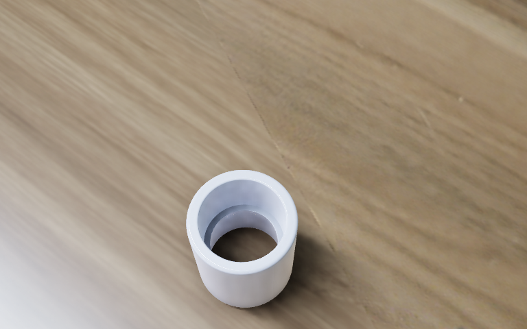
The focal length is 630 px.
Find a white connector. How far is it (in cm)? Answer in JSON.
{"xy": [249, 198], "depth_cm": 20.7}
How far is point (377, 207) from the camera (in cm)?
23.5
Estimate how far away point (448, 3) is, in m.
0.277
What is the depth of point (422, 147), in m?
0.246
